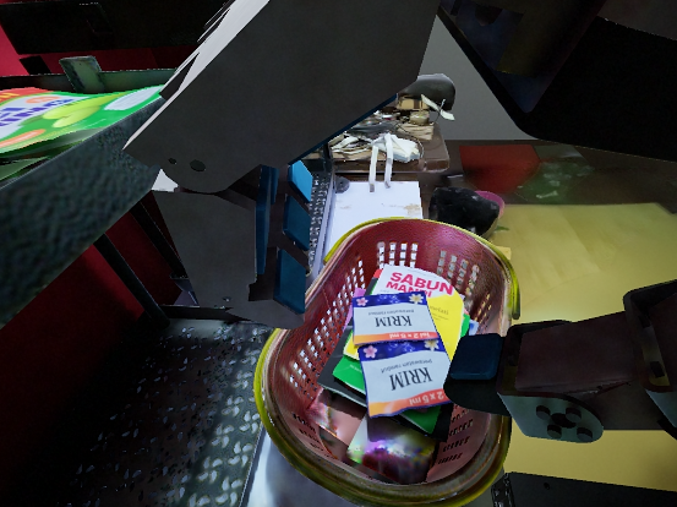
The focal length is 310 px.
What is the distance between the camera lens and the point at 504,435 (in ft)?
0.669

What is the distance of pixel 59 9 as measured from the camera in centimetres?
23.9

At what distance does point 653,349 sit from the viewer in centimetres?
8.5

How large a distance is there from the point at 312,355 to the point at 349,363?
48mm

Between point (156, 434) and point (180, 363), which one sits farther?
point (180, 363)

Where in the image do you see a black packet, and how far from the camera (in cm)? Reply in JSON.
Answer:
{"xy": [325, 377], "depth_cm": 30.1}

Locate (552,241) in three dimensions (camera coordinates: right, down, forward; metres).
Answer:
(1.079, -0.060, 1.471)

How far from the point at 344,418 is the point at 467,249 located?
220mm

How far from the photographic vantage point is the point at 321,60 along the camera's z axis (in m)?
0.048

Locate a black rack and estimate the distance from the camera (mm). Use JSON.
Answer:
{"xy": [137, 20], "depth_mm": 237}

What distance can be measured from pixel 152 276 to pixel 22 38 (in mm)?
304

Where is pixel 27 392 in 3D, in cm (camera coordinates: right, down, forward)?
(-30.7, 13.7, 32.9)

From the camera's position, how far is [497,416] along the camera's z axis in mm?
211

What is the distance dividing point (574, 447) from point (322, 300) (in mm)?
1026

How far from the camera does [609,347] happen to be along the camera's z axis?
0.088 meters

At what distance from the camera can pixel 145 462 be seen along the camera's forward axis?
33.5cm

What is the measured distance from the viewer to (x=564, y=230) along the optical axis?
152.0 cm

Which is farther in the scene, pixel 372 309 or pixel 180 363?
pixel 180 363

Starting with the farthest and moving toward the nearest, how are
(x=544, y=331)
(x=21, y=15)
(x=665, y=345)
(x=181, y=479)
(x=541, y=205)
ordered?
1. (x=541, y=205)
2. (x=181, y=479)
3. (x=21, y=15)
4. (x=544, y=331)
5. (x=665, y=345)
